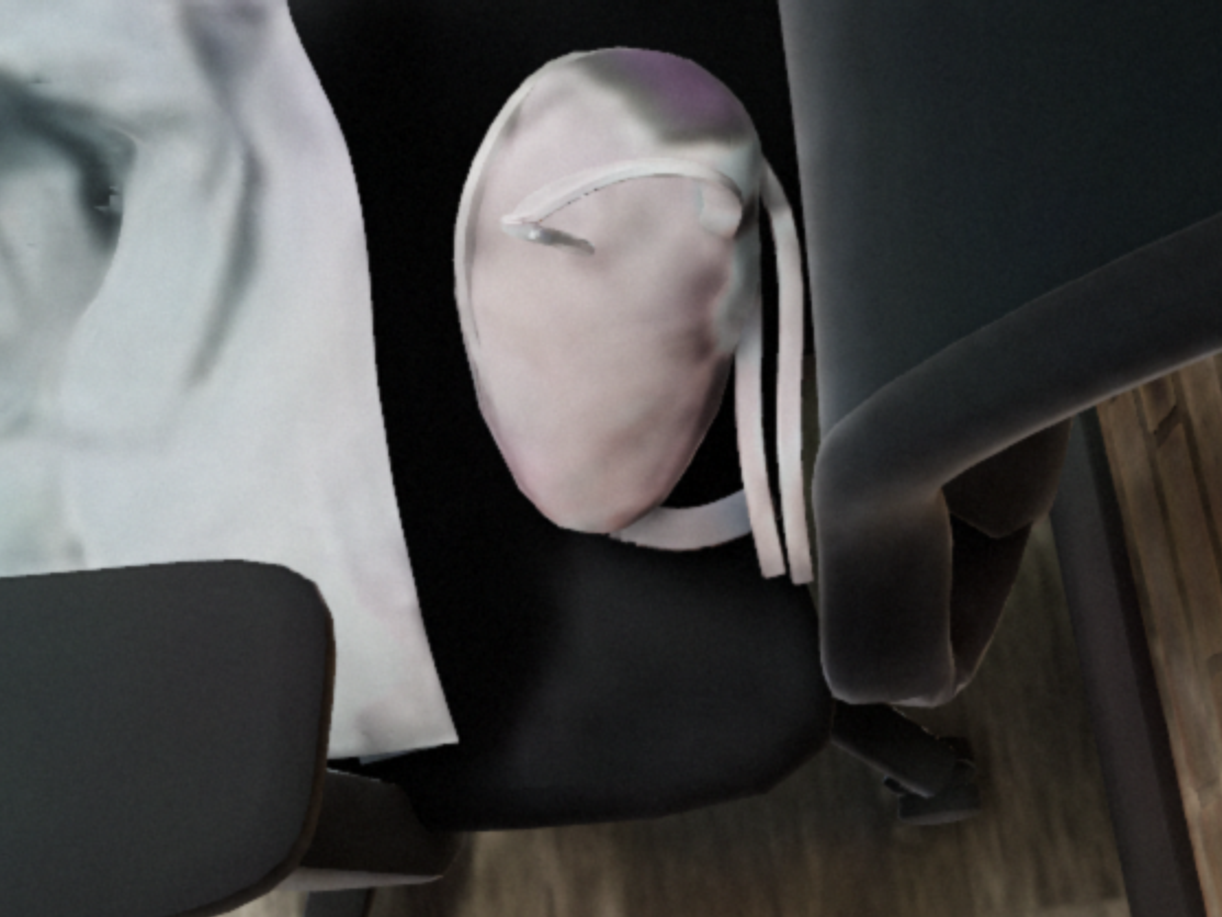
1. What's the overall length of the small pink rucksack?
Roughly 186 mm.
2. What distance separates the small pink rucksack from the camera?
Roughly 578 mm.
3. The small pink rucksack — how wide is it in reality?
Roughly 118 mm.
